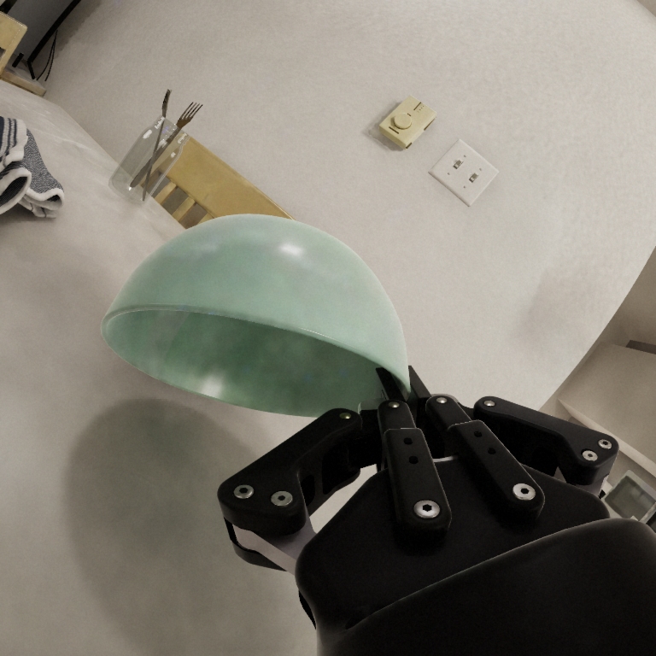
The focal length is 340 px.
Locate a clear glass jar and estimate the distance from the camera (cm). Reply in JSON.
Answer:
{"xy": [144, 150], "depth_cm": 39.8}

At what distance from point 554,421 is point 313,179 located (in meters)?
0.694

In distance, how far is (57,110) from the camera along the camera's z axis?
0.520 meters

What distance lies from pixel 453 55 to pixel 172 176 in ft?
2.360

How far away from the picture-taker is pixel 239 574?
0.130 meters

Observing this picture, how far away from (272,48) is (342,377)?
910 millimetres

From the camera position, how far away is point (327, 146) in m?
0.670

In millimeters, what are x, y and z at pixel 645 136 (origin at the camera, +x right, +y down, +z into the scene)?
(849, -513, 503)

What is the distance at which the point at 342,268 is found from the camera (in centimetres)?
11.5

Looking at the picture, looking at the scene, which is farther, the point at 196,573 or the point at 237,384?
the point at 237,384

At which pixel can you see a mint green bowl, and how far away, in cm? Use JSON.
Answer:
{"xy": [196, 318], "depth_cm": 20.4}

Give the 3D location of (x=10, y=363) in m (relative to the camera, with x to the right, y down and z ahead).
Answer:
(-0.161, 0.018, 0.116)

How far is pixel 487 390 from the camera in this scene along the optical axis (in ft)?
2.143

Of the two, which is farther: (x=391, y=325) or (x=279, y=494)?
(x=391, y=325)

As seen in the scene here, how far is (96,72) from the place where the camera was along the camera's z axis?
78.1 cm

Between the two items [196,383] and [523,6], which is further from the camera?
[523,6]

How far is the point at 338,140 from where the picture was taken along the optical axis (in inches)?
26.15

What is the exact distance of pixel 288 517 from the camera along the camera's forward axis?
71 mm

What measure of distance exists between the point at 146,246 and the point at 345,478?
0.376 meters
